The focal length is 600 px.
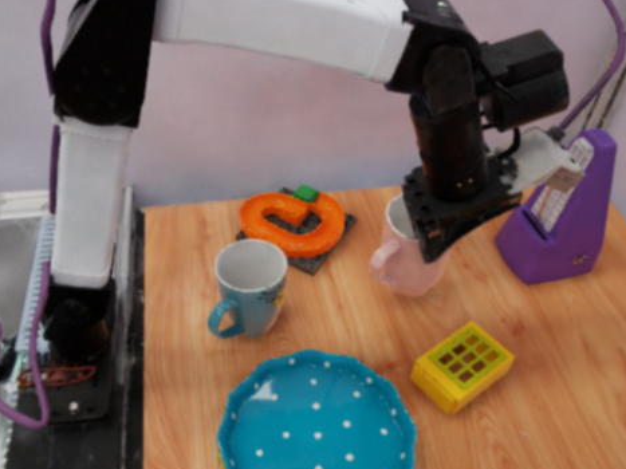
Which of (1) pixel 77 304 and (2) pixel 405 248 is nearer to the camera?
(1) pixel 77 304

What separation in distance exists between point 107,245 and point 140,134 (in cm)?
36.4

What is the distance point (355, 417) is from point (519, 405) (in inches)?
7.76

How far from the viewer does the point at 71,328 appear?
601 mm

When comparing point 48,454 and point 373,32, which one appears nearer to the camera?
point 373,32

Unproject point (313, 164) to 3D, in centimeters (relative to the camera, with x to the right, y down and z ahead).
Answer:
(-0.1, -11.2, 96.9)

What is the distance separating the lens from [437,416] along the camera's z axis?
0.67m

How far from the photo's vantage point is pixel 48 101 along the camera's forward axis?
31.83 inches

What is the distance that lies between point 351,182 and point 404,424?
485 millimetres

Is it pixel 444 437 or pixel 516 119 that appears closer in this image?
pixel 516 119

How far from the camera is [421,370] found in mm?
680

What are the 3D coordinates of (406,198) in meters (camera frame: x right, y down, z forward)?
(0.093, -0.035, 0.609)

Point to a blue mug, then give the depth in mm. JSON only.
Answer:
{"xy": [262, 294], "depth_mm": 656}

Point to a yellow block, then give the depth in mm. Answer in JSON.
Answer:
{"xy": [452, 399], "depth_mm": 656}

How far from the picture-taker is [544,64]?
495 mm

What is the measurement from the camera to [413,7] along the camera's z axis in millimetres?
450

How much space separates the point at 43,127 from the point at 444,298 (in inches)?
23.71

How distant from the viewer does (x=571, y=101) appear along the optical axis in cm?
97.6

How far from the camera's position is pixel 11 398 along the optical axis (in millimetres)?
650
